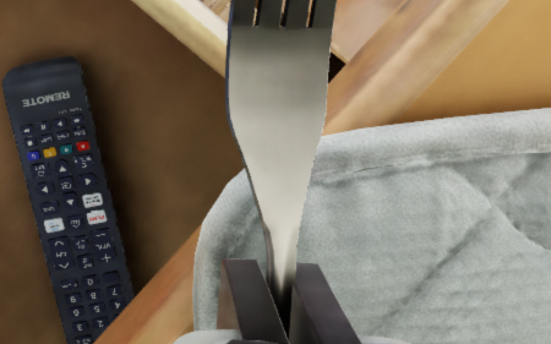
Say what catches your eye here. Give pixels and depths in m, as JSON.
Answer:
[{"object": "black remote", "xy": [59, 142], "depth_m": 0.423}, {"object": "utensil", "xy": [285, 138], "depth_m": 0.157}]

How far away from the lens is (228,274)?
0.16 m

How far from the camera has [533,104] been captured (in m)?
0.21

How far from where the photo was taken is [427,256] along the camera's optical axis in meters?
0.20

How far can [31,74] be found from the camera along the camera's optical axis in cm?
41.3

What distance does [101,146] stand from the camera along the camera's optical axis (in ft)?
1.48

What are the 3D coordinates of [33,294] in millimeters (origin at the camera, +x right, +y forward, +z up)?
(-142, 472, -73)

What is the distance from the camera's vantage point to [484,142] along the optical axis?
195 mm

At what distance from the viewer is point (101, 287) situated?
0.45 m

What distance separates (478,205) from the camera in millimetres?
202

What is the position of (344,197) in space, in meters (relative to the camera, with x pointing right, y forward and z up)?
(0.015, 0.194, -0.006)

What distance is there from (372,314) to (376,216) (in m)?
0.03

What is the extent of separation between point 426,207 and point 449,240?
0.01 m

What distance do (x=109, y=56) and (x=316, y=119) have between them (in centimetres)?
29.7
